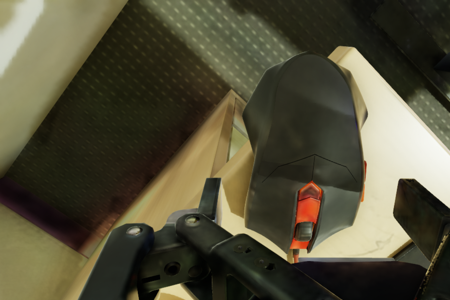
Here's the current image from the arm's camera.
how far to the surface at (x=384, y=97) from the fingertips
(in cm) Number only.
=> 7.0
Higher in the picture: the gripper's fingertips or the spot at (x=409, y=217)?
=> the gripper's fingertips
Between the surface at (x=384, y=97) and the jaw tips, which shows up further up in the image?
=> the surface at (x=384, y=97)
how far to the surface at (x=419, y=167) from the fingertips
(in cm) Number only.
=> 8.2
